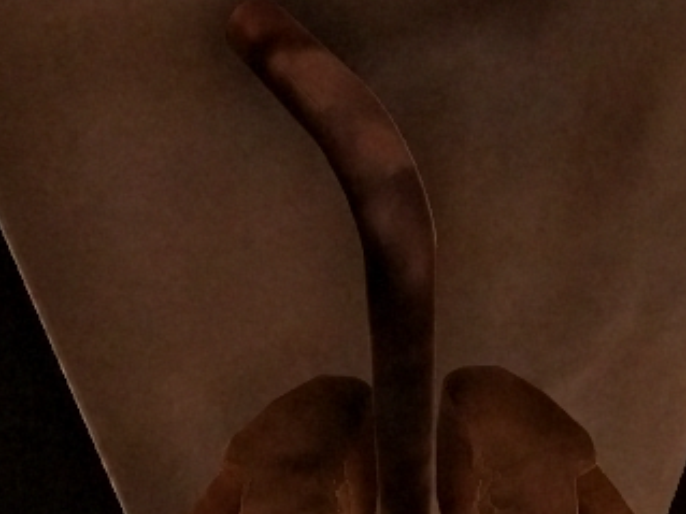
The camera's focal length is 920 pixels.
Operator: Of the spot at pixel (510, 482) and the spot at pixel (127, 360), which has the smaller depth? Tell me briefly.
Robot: Going with the spot at pixel (510, 482).
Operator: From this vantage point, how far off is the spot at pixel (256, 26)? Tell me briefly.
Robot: Roughly 94 mm from the viewpoint.
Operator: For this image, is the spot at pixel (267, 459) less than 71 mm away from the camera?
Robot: no
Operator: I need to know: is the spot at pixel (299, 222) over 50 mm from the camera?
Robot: yes
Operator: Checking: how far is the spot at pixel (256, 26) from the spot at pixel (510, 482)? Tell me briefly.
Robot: Looks like 52 mm.
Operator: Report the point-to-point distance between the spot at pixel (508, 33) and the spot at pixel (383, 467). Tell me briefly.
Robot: Straight line: 57 mm.
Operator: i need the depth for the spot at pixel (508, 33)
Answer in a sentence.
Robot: The depth is 119 mm.
